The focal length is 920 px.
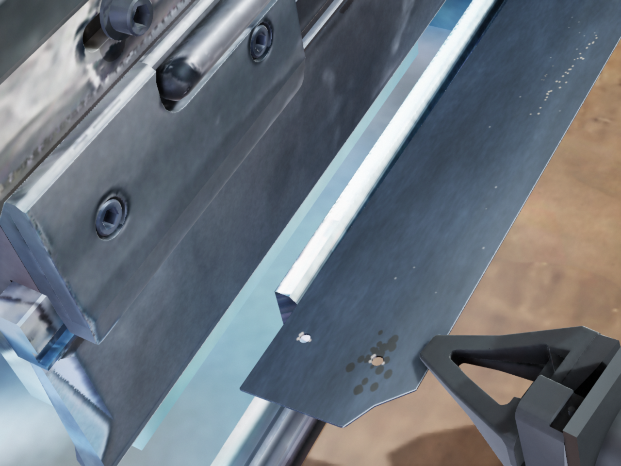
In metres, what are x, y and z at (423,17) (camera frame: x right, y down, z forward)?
(0.065, -0.124, 0.528)

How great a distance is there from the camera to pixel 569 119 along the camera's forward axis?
529 millimetres

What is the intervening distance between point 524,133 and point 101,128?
0.319m

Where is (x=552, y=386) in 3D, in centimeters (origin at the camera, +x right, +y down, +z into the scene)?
(9.4, 6.0, 35.8)

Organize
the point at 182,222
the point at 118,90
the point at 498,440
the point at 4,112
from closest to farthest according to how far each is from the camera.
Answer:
the point at 4,112
the point at 118,90
the point at 182,222
the point at 498,440

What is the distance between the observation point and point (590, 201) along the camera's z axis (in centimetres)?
58.4

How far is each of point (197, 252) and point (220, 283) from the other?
3.0 cm

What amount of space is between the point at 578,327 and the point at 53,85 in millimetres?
248

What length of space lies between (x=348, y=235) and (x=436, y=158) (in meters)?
0.073

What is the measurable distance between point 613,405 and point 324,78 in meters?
0.198

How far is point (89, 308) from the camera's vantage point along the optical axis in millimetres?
295

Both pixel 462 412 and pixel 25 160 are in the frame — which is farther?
pixel 462 412

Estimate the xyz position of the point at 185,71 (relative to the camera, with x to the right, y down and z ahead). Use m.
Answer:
(-0.040, -0.052, 0.295)

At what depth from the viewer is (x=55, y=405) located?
35.2 centimetres

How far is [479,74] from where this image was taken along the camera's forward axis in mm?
580

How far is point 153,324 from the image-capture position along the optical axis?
37.2 centimetres

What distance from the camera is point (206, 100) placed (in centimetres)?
31.7

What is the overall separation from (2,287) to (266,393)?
174mm

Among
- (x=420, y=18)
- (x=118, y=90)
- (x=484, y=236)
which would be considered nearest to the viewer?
(x=118, y=90)

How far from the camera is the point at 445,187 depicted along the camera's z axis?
51.8 centimetres

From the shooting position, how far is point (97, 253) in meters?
0.289

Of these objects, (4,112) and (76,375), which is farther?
(76,375)

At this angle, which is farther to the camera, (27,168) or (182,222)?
(182,222)
